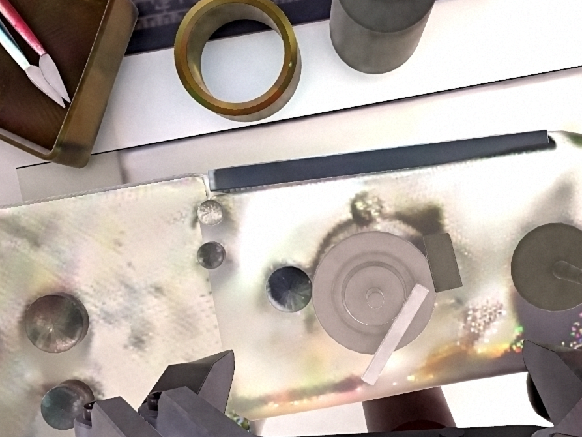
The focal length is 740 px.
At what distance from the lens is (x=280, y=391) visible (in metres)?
0.294

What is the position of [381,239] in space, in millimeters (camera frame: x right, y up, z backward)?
(35, -8, -287)

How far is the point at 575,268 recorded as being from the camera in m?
0.257

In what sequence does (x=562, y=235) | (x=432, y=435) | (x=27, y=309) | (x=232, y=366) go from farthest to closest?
(x=27, y=309), (x=562, y=235), (x=232, y=366), (x=432, y=435)

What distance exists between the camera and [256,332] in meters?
0.294

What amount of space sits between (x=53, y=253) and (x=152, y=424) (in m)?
0.158

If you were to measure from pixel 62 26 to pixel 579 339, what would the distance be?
398mm

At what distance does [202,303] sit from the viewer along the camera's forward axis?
0.967ft

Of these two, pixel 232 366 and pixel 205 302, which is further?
pixel 205 302

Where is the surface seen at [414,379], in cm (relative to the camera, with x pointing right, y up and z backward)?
(4.9, -6.4, -29.0)

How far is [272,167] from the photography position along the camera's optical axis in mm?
293

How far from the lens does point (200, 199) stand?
0.294m

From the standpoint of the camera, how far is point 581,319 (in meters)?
0.284

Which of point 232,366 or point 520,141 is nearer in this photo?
point 232,366

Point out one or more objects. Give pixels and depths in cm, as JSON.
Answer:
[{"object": "grey hollow cylinder", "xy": [370, 15], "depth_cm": 37.8}, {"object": "gold hollow cylinder", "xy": [284, 89], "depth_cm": 46.6}, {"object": "thread snips", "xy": [47, 74], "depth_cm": 51.6}]

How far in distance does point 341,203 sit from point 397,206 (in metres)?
0.022

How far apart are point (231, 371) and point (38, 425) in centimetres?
12.2

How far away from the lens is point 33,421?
0.302 metres
